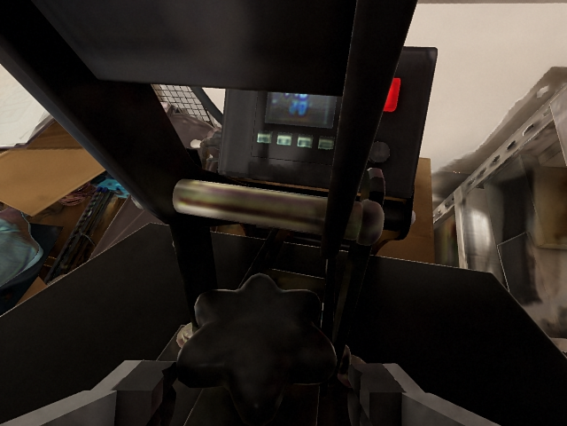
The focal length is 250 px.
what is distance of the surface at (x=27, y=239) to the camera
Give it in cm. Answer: 38.2 centimetres.
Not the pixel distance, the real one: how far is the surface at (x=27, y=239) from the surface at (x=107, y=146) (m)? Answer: 0.486 metres.
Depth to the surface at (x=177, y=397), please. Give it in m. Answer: 0.131 metres.
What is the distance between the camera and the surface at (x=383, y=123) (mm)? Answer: 180 millimetres.
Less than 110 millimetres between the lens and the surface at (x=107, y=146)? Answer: Yes.
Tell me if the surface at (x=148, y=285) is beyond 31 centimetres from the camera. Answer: No.
